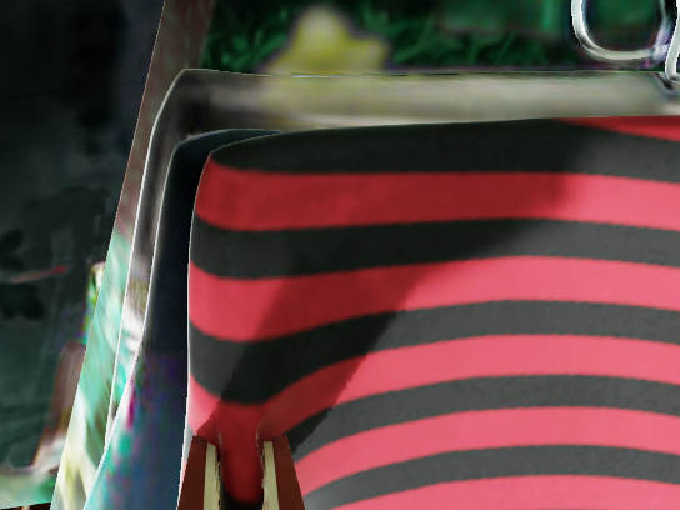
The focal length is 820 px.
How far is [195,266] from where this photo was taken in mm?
189

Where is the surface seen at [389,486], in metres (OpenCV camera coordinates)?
(0.013, 0.067, 0.250)

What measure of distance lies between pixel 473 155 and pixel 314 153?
45 millimetres

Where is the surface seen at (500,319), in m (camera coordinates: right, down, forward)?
(0.044, 0.018, 0.244)

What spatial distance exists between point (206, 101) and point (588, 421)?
159 millimetres

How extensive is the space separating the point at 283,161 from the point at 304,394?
60 millimetres

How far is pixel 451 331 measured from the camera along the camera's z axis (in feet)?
0.77

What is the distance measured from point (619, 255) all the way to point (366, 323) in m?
0.08

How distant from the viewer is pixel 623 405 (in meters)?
0.28

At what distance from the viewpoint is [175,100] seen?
0.21 metres

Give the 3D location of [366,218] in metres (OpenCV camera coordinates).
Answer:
(0.006, -0.009, 0.201)

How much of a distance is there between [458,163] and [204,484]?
9.8 centimetres

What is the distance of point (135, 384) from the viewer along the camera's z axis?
0.21 metres

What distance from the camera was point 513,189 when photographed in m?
0.22

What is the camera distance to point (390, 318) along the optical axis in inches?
8.68

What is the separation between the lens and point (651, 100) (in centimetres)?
27.5

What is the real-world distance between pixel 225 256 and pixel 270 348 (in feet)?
0.08

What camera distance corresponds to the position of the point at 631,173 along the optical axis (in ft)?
0.77
